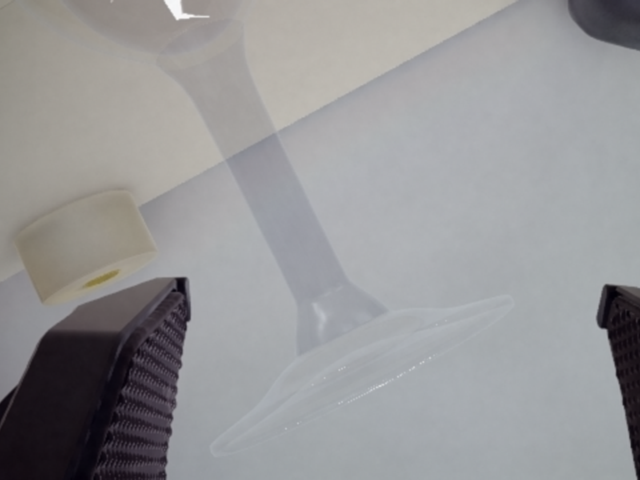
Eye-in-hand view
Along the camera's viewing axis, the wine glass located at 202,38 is 17.8 cm out.
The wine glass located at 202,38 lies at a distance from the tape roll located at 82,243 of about 47.9 cm.
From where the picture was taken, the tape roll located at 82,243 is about 63.1 cm away.
